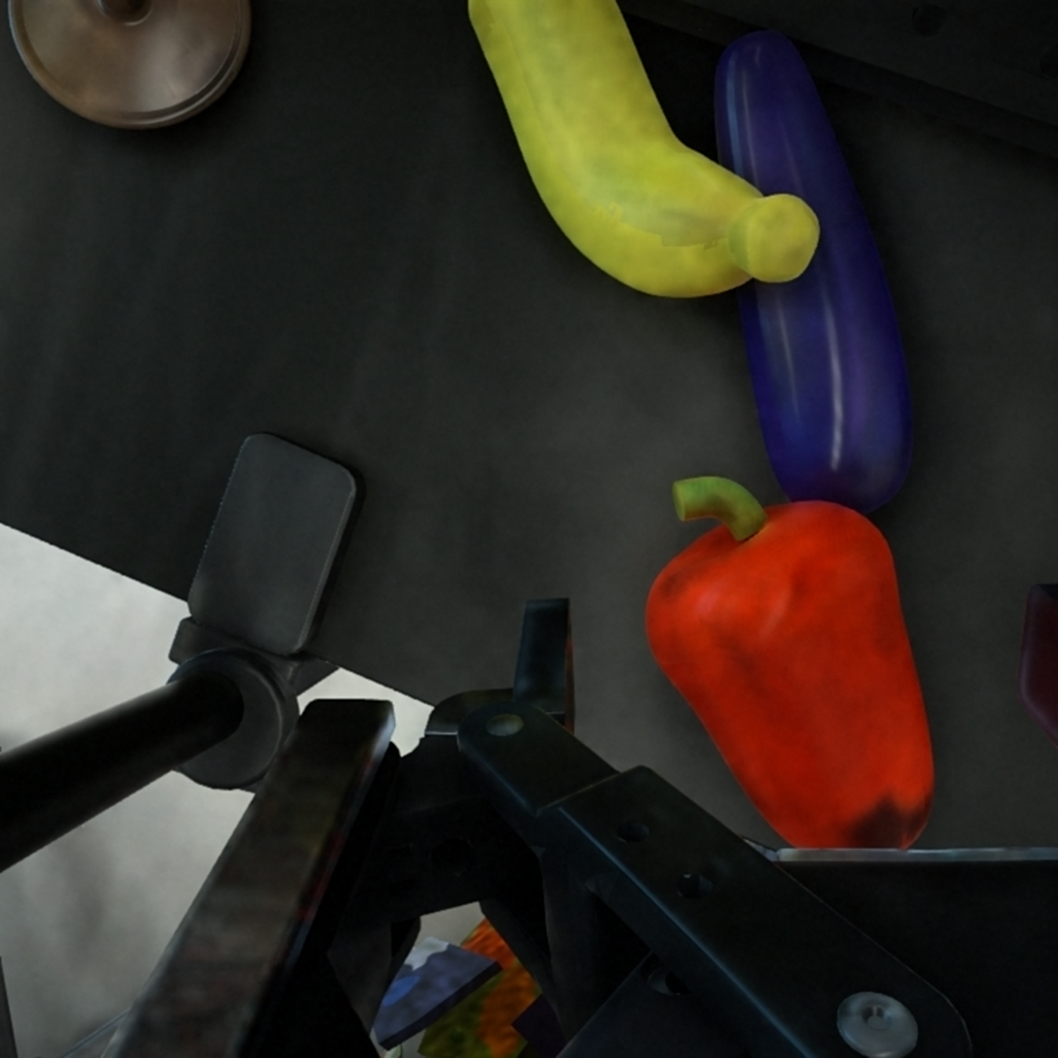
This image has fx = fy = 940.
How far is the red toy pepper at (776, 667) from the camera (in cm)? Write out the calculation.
True size ≈ 4.3 cm
Edges: (678, 689), (907, 640)
Apparent size = √((907 − 678)² + (689 − 640)²) = 234 px
Depth = focal length × true size / apparent size = 940 × 4.3 / 234 = 17.3 cm
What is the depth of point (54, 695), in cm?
100.4
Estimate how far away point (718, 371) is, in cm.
20.7
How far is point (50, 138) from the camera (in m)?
0.220
